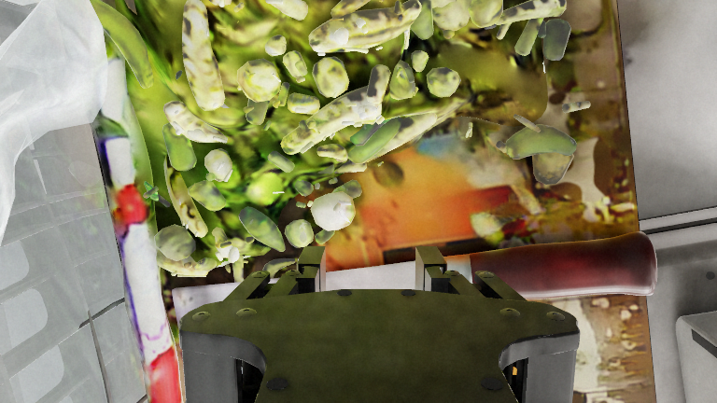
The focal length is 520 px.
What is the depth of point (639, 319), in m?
0.320
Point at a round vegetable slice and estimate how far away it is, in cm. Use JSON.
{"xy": [333, 206], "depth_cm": 31.7}
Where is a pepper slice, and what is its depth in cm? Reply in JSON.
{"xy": [555, 161], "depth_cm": 30.4}
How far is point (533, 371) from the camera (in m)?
0.108
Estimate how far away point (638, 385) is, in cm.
32.6
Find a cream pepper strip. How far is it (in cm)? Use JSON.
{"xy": [181, 194], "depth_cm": 32.4}
